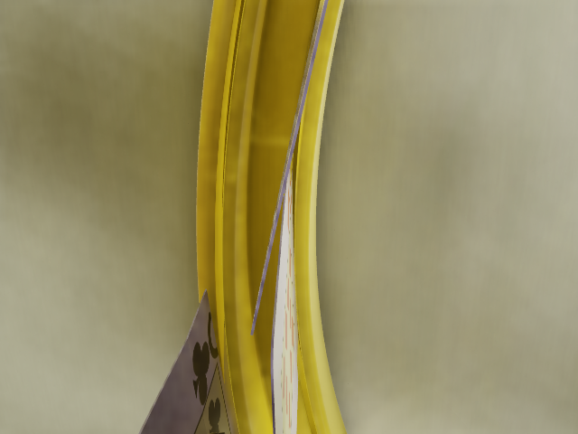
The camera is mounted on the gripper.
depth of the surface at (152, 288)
Approximately 0.179 metres
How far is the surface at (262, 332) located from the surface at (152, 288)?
Approximately 0.037 metres
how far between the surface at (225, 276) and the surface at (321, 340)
Approximately 0.063 metres
